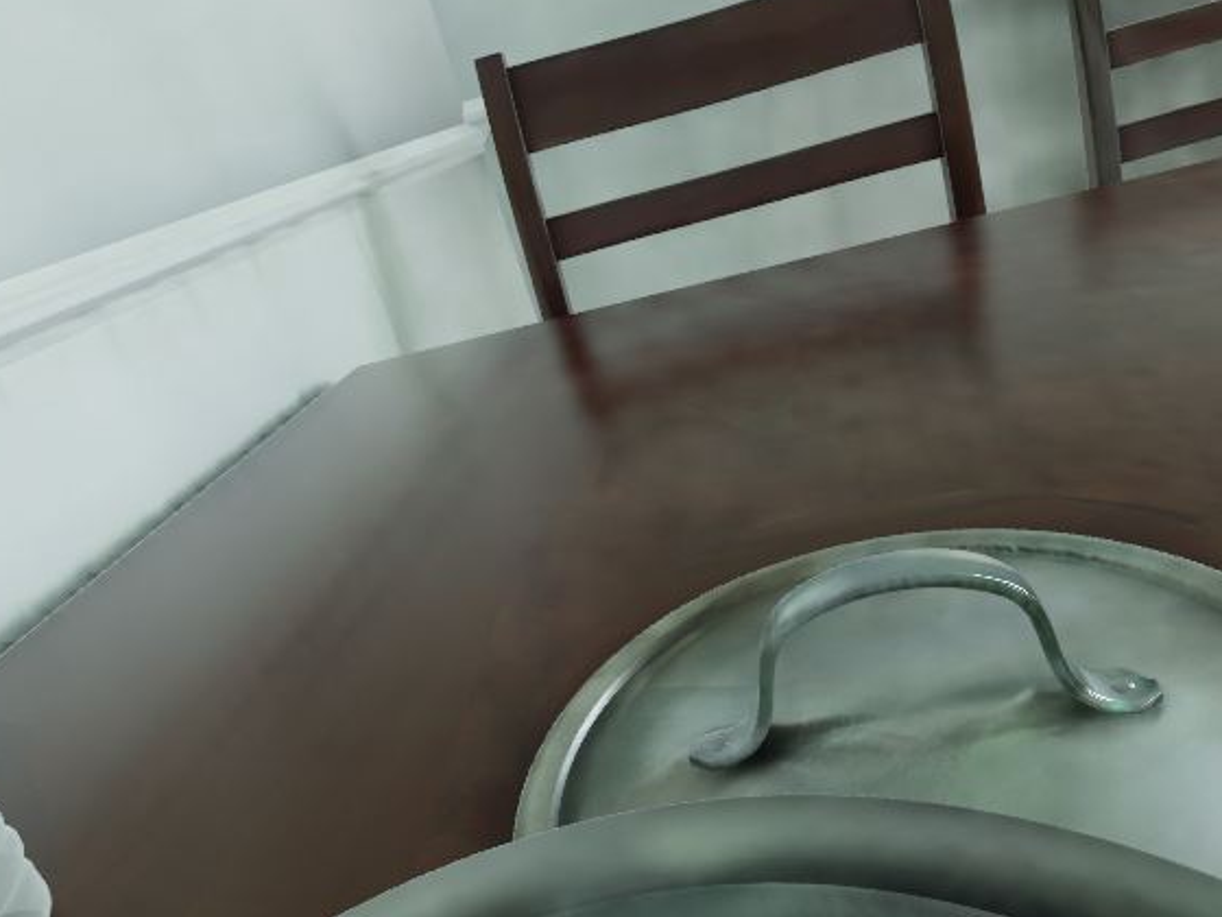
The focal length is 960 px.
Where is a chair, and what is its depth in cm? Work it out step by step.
Location: (701, 66)
Edge pixels: (504, 182), (961, 67)
Apparent size = sqrt((961 - 504)^2 + (182 - 67)^2) = 471 px
Physical size ≈ 40.6 cm
Depth = focal length * physical size / apparent size = 960 * 40.6 / 471 = 82.8 cm
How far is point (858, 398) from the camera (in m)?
0.428
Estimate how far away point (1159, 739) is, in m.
0.199
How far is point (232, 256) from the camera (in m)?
0.672
